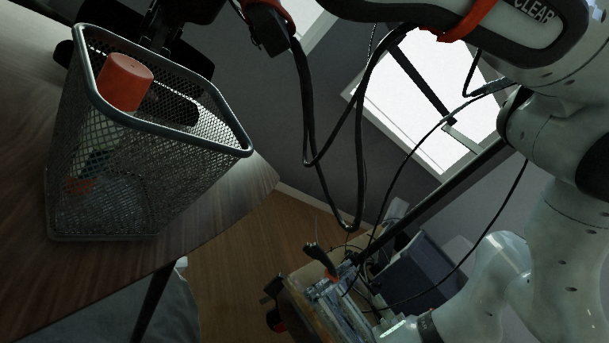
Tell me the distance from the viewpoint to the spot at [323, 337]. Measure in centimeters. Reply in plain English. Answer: It's roughly 68.3 cm from the lens.
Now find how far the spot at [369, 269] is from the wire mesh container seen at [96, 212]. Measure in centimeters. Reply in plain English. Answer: 99.4 cm
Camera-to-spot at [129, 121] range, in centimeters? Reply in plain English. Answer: I'd say 13.7 cm.
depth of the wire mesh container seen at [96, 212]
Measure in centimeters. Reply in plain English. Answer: About 17.9 cm.
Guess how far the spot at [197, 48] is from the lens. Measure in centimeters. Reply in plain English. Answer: The spot at [197, 48] sits about 177.9 cm away.
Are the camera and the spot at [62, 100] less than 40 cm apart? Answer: Yes.
